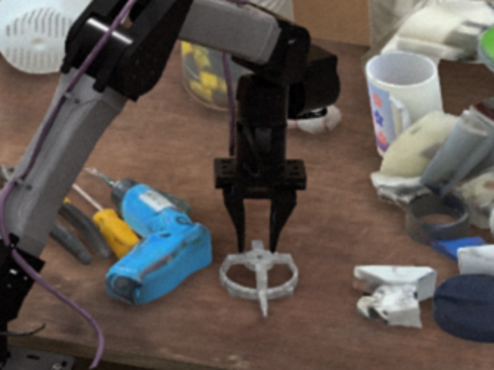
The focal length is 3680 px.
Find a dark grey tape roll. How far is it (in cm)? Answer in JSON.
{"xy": [431, 201], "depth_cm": 428.3}
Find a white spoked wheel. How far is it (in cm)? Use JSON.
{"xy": [258, 254], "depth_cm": 415.0}
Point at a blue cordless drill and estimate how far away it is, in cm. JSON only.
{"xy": [165, 233], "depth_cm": 415.4}
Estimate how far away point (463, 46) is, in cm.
437.0
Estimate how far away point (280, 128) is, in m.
4.11
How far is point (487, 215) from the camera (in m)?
4.25
